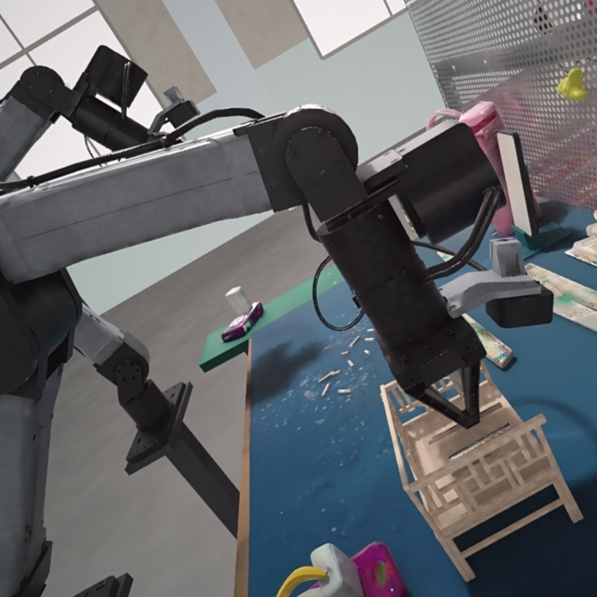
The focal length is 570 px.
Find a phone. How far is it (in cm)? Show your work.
Pixel: (525, 213)
Edge pixels: (507, 130), (528, 236)
Span in pixels = sqrt((528 - 507)^2 + (236 - 130)^2) = 108 px
True span: about 15.3 cm
Distance = focal length * true span / span in pixels = 570 * 15.3 / 108 = 80.8 cm
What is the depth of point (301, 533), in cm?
55.9
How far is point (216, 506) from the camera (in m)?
1.014
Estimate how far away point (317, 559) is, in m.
0.423
